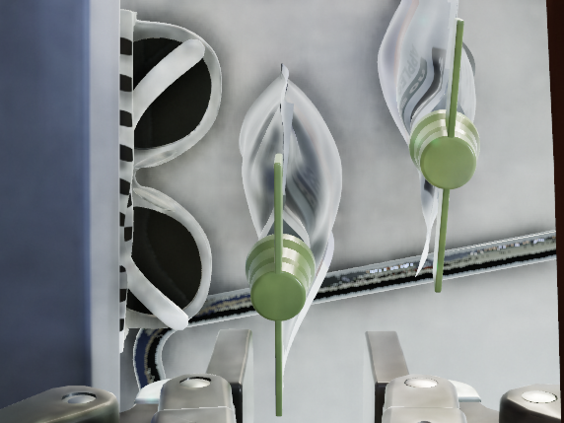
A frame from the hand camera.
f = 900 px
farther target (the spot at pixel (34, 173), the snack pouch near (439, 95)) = The snack pouch near (439, 95)
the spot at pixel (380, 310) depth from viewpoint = 35.6 centimetres
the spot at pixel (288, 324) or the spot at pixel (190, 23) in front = The spot at pixel (288, 324)
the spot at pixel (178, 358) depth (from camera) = 36.6 centimetres
